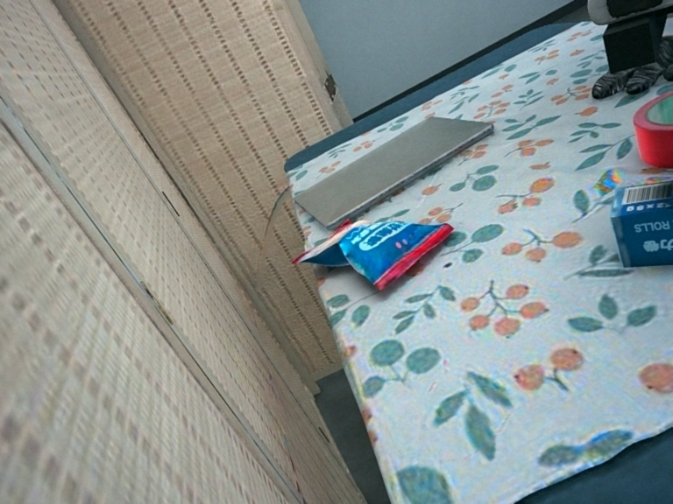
[request] Find the distance between pixel column 472, row 79 and the grey laptop at column 404, row 164. Answer in mm.
[reply] 420
[request] I'm wondering how far pixel column 258, row 231 is from pixel column 283, row 250. Answer in mm.
[reply] 89
[request] Of pixel column 146, row 294 and pixel column 258, row 231, which lies nearer to the camera?
[reply] pixel column 146, row 294
[request] Next, the distance between pixel column 146, row 294 and pixel column 515, row 74. Answer in mm.
[reply] 857
[request] Pixel column 540, row 395 closer than 250 millimetres to the lens?
[reply] No
[request] Estimate the camera's range to the grey laptop at column 404, row 164. Answer in mm.
[reply] 808
